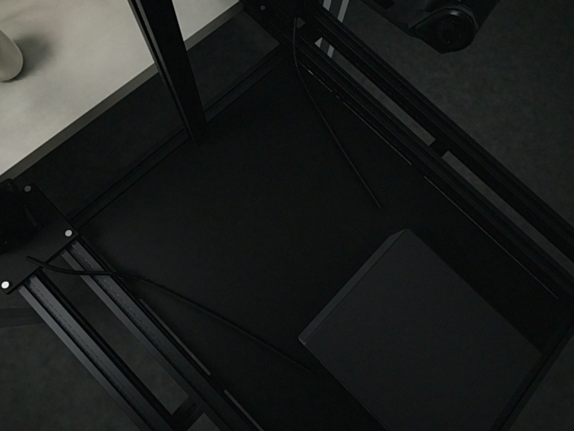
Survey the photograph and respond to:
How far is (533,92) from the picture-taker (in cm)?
155.6

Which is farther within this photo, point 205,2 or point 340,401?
point 205,2

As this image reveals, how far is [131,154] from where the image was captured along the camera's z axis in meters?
1.326

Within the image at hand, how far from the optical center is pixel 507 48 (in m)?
1.601

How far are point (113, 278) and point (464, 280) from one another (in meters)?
0.517

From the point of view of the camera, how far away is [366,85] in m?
1.488

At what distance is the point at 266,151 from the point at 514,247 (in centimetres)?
45.0

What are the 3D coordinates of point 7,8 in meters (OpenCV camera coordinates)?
(-0.481, -0.356, 0.591)

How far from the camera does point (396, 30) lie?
1.571 m

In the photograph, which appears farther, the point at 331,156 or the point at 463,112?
the point at 463,112

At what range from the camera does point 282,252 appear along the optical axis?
0.554 metres

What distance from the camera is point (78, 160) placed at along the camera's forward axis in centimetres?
130.2

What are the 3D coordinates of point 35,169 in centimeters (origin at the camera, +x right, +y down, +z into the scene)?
(-94.2, -17.4, 128.1)

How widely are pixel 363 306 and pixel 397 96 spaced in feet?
1.298

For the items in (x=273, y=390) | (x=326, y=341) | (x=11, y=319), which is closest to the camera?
(x=326, y=341)

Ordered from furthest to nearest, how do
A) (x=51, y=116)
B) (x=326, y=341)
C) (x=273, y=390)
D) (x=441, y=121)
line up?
(x=441, y=121) → (x=51, y=116) → (x=273, y=390) → (x=326, y=341)

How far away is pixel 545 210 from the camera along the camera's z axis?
589 millimetres

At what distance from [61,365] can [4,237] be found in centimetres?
89.7

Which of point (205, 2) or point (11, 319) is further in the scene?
point (11, 319)

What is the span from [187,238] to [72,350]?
0.714 ft

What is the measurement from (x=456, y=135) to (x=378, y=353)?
40.7 centimetres

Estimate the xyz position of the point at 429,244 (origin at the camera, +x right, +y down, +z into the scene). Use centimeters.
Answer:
(24.4, 4.9, 57.9)

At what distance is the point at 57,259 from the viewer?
1.212 m
